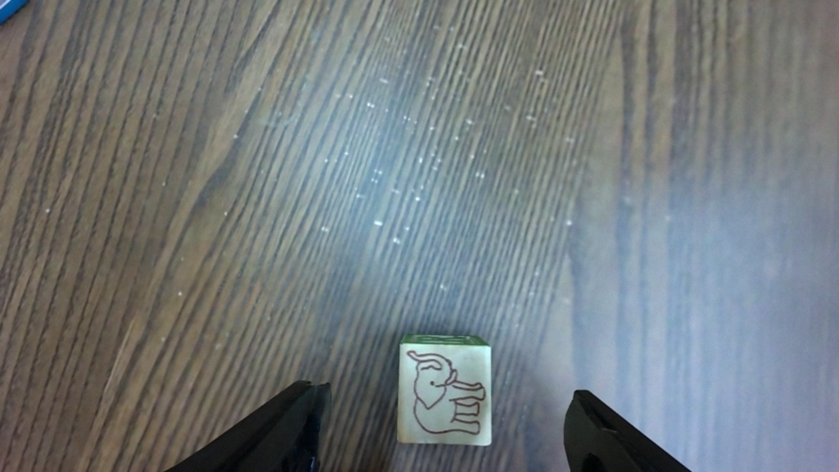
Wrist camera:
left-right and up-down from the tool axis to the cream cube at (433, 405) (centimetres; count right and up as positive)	(-0.3, -2.1)
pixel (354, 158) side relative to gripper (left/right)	left
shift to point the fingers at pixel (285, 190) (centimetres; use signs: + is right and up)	(-6.8, 3.2)
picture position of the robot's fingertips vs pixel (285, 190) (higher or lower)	lower
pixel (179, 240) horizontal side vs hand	left
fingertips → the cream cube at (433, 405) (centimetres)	3.0
